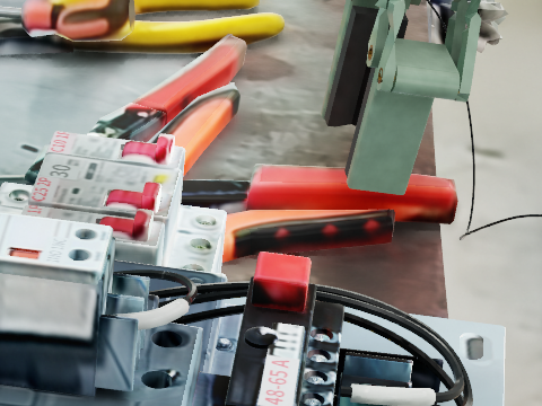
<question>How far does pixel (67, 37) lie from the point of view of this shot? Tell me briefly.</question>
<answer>107.8 centimeters, roughly.</answer>
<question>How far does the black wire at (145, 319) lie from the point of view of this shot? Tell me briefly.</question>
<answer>62.6 centimeters, roughly.</answer>
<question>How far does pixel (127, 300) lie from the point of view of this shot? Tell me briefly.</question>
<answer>62.8 centimeters, roughly.</answer>
